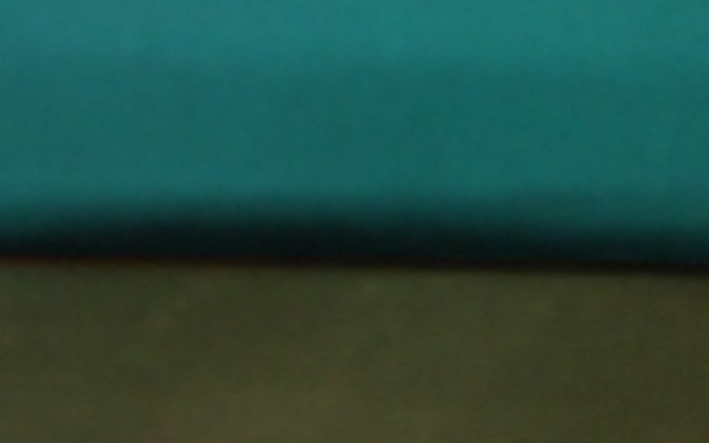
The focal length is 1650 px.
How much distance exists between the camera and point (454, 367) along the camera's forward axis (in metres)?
0.174

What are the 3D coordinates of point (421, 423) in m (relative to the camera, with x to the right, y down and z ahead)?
(0.007, 0.020, 0.162)

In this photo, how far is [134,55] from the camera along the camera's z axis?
19.3 cm

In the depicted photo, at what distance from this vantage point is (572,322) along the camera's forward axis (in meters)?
0.184

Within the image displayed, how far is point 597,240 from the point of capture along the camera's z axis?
20.0 centimetres

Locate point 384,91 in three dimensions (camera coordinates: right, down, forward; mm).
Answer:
(4, -15, 193)

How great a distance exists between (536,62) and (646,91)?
0.044 feet

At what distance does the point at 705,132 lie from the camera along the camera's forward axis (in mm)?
192

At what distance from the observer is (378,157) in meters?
0.197

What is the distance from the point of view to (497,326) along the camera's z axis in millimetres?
183

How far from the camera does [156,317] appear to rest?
18.7 cm

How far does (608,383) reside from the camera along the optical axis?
17.0 centimetres

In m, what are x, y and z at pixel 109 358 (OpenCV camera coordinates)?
(-0.026, 0.014, 0.178)
